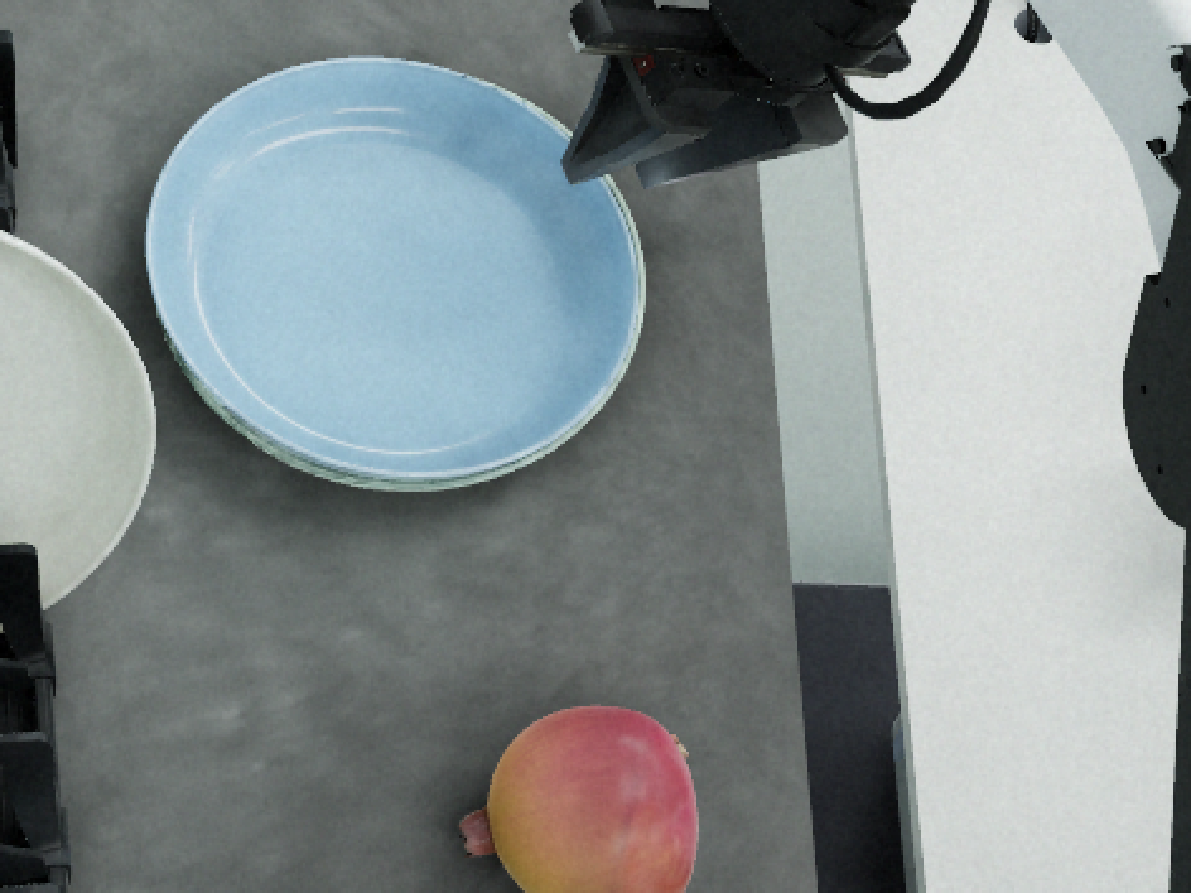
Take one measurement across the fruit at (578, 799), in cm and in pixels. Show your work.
Actual size ≈ 7.2 cm
Edges: (490, 799), (696, 799)
Apparent size = 696 - 490 = 206 px
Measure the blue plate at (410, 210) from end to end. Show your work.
Actual size ≈ 19.7 cm
Edges: (146, 269), (637, 269)
Apparent size = 637 - 146 = 491 px
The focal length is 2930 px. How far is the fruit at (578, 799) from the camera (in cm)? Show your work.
Depth = focal length * actual size / apparent size = 2930 * 7.2 / 206 = 102.4 cm
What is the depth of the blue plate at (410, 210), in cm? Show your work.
Depth = focal length * actual size / apparent size = 2930 * 19.7 / 491 = 117.6 cm
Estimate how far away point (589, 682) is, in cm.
110.6
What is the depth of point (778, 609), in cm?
113.0
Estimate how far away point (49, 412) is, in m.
1.053
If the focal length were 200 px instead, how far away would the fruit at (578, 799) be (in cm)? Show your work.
Depth = focal length * actual size / apparent size = 200 * 7.2 / 206 = 7.0 cm
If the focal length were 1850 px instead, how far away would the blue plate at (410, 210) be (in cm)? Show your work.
Depth = focal length * actual size / apparent size = 1850 * 19.7 / 491 = 74.2 cm
